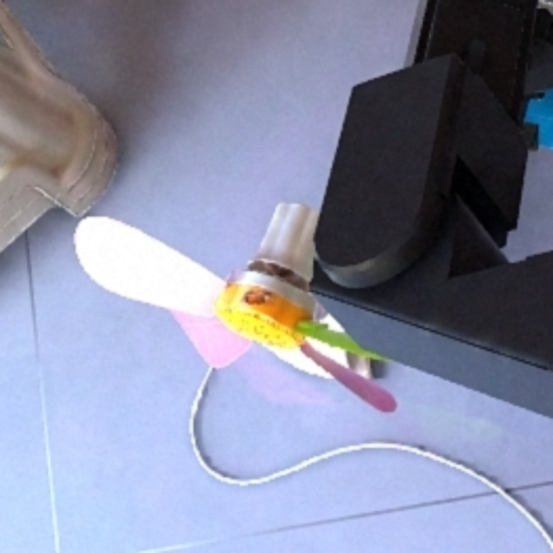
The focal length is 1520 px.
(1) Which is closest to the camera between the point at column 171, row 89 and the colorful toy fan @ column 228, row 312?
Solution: Between the point at column 171, row 89 and the colorful toy fan @ column 228, row 312, the one that comes first in depth is the colorful toy fan @ column 228, row 312.
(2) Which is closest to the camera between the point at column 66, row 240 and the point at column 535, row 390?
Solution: Between the point at column 66, row 240 and the point at column 535, row 390, the one that comes first in depth is the point at column 535, row 390.
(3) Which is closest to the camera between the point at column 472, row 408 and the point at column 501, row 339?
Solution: Between the point at column 472, row 408 and the point at column 501, row 339, the one that comes first in depth is the point at column 501, row 339.
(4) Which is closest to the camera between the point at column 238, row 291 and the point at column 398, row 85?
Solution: Between the point at column 238, row 291 and the point at column 398, row 85, the one that comes first in depth is the point at column 398, row 85.
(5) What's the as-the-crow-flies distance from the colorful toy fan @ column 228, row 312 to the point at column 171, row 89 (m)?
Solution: The distance of the colorful toy fan @ column 228, row 312 from the point at column 171, row 89 is about 0.401 m.
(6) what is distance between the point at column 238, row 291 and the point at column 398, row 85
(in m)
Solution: The vector from the point at column 238, row 291 to the point at column 398, row 85 has a length of 0.286 m.
